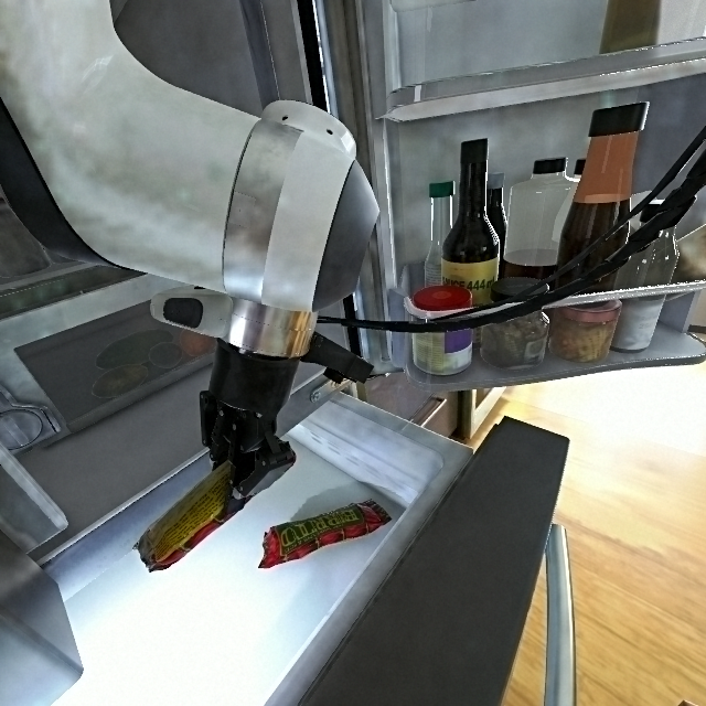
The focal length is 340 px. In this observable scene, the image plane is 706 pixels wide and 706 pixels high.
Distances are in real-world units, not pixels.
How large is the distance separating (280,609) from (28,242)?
0.602 meters

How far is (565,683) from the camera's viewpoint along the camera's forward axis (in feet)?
0.879

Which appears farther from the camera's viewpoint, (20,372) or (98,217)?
(20,372)

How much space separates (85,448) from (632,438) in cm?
180.6

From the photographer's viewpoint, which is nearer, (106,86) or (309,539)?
(106,86)

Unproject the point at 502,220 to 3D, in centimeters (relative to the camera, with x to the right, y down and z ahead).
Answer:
(18.7, -16.6, 42.6)

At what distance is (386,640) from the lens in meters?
0.263

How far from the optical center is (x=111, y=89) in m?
0.139

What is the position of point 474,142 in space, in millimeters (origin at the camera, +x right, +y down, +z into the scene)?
(121, -208, 336)

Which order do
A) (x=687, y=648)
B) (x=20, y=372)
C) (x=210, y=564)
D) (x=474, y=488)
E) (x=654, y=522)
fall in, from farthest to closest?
1. (x=654, y=522)
2. (x=687, y=648)
3. (x=210, y=564)
4. (x=20, y=372)
5. (x=474, y=488)

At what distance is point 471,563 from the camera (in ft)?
0.993

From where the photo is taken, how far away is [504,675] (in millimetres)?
237

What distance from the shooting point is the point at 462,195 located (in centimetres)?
36.7

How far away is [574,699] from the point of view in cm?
26.1

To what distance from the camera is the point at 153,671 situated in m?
0.392

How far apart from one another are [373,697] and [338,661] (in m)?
0.033

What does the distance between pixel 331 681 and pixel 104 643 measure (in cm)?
36.3
